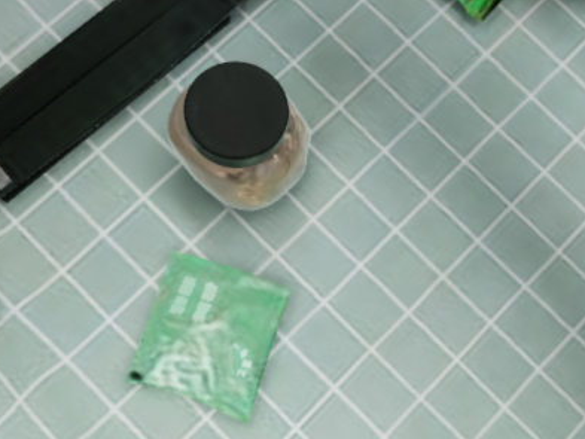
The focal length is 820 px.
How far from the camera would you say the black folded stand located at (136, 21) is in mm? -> Depth: 603 mm.
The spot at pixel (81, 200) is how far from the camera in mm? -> 581 mm.
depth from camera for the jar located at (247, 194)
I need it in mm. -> It's roughly 548 mm from the lens.
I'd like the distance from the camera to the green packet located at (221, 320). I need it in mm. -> Looks like 560 mm.
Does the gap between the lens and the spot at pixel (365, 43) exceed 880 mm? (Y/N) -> N
